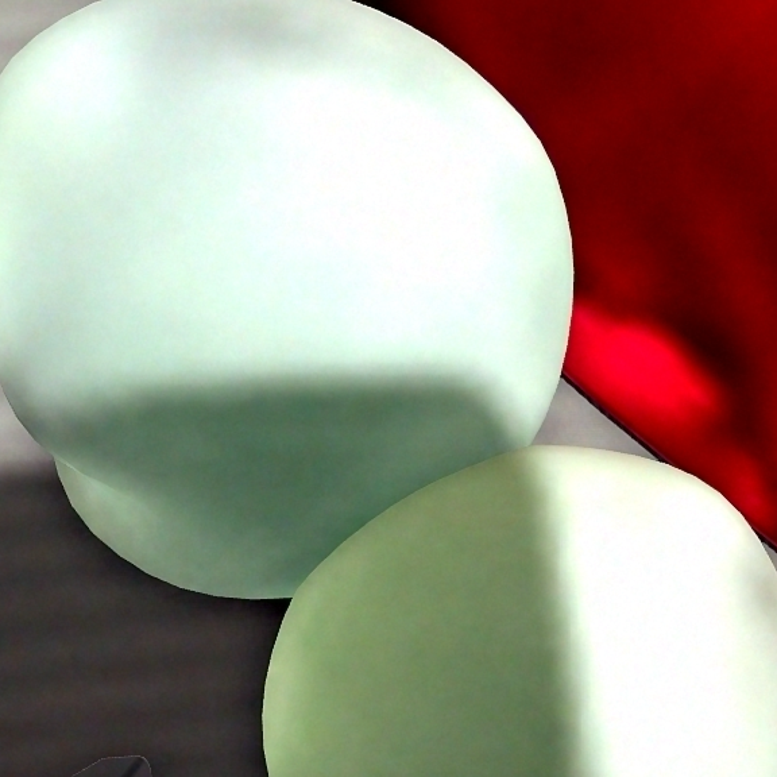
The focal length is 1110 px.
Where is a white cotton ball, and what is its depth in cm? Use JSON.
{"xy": [247, 186], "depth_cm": 11.3}
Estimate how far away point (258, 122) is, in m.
0.11
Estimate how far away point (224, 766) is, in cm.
13.7
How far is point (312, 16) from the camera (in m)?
0.12
